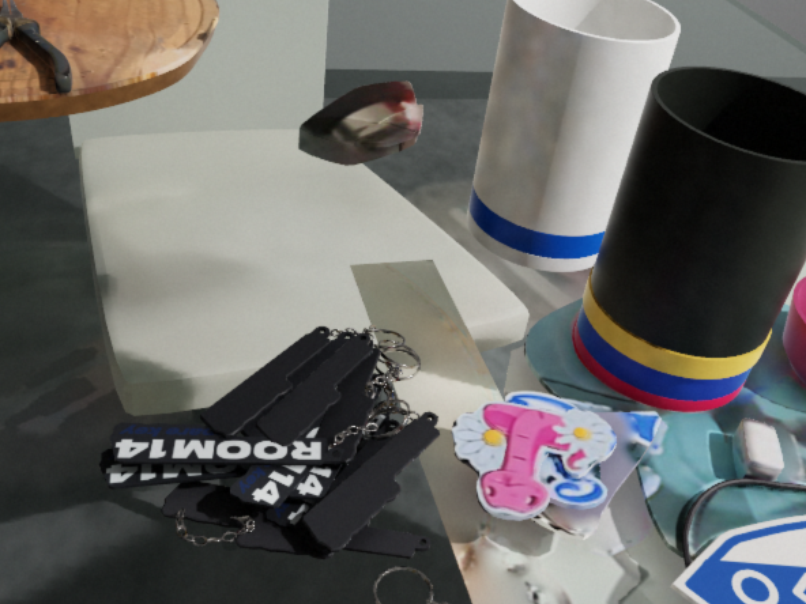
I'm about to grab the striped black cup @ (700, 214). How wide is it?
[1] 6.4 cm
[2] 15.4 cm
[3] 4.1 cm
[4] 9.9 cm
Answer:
[4] 9.9 cm
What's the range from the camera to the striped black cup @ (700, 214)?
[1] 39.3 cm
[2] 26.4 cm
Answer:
[1] 39.3 cm
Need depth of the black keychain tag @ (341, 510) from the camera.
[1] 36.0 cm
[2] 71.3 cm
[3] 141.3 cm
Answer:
[1] 36.0 cm
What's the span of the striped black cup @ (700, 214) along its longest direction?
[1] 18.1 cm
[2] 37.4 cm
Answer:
[1] 18.1 cm
